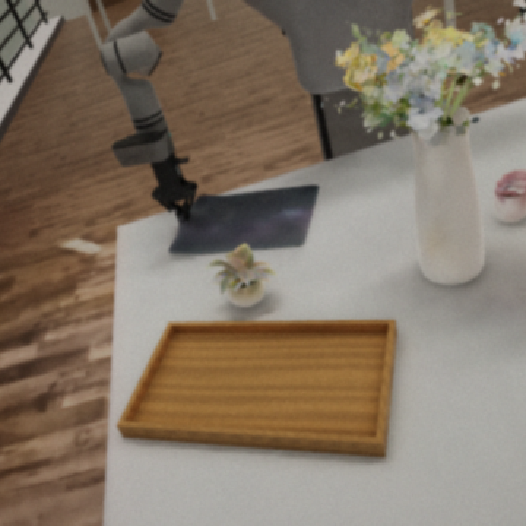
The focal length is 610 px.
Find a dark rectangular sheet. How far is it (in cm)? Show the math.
Location: (215, 216)
Edge pixels: (178, 227), (312, 215)
Size in the image = √((312 − 178)² + (227 − 215)²) = 135 px
Physical size ≈ 26.0 cm
Distance from the camera = focal length × physical size ÷ size in the image = 610 × 26.0 ÷ 135 = 117.5 cm
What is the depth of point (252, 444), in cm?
73.9
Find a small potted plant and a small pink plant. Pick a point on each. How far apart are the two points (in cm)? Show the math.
Small potted plant: pixel (237, 273), depth ≈ 92.8 cm
Small pink plant: pixel (507, 196), depth ≈ 92.2 cm
Gap across the image ≈ 42.4 cm
Depth gap = 92.8 − 92.2 = 0.6 cm
Straight-line distance = √(gap across the image² + depth gap²) = √(42.4² + 0.6²) = 42.4 cm
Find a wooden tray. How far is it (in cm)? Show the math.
Location: (205, 434)
Edge pixels: (121, 425), (385, 445)
Size in the image = √((385 − 121)² + (445 − 425)²) = 265 px
Physical size ≈ 33.2 cm
Distance from the camera = focal length × physical size ÷ size in the image = 610 × 33.2 ÷ 265 = 76.4 cm
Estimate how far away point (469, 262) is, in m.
0.845
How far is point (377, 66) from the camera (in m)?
0.731
